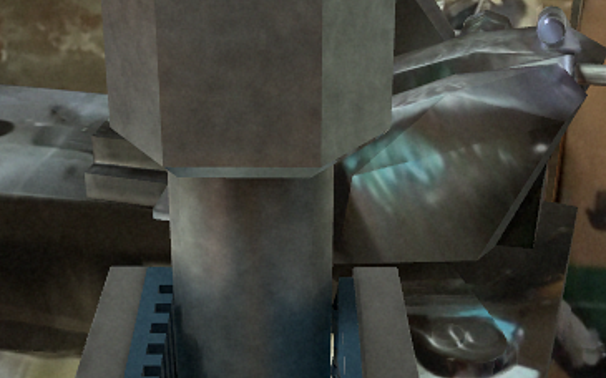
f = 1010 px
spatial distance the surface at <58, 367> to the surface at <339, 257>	0.14 m.
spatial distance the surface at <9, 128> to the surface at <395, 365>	0.46 m.
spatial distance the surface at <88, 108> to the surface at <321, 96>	0.48 m.
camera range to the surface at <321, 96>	0.11 m.
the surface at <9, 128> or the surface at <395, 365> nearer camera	The surface at <395, 365>.
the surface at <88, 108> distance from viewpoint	0.57 m.
